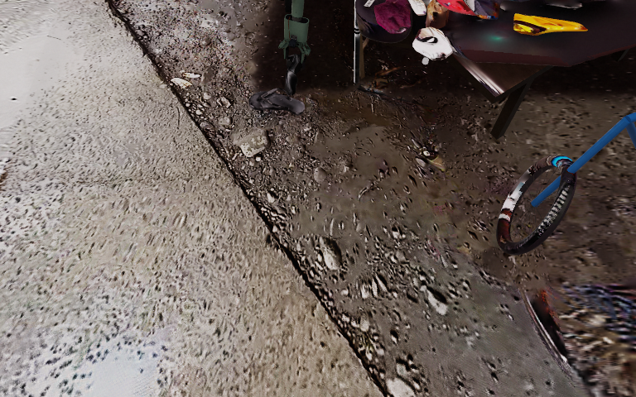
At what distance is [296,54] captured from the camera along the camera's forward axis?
2.568 meters

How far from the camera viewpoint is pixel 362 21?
6.811ft

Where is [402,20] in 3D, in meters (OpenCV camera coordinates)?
(0.292, -0.615, 2.002)

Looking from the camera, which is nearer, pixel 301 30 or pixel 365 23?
pixel 365 23

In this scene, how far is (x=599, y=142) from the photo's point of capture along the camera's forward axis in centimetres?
173.6

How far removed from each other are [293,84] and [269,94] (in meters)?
0.116

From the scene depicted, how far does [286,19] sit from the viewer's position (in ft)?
7.620

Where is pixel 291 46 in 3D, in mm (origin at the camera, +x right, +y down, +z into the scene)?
(-107, -621, 2374)

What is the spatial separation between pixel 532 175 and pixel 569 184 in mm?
272

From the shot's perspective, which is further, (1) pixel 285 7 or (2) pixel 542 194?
(1) pixel 285 7

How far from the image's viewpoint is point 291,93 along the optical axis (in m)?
2.462

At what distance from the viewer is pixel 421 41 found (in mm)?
1996

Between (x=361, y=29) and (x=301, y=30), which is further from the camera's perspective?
(x=301, y=30)

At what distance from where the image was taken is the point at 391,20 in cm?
200.5

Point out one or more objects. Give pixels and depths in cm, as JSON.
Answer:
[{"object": "blue bicycle", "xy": [567, 173], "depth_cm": 183.4}, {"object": "dark grey flip flop", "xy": [293, 104], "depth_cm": 247.8}, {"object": "purple cloth", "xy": [397, 11], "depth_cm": 202.6}, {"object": "black shoe", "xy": [292, 83], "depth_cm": 246.4}]

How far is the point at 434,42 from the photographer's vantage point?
6.533ft

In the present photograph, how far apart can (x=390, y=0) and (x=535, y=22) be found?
1.698ft

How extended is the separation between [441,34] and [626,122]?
68.1cm
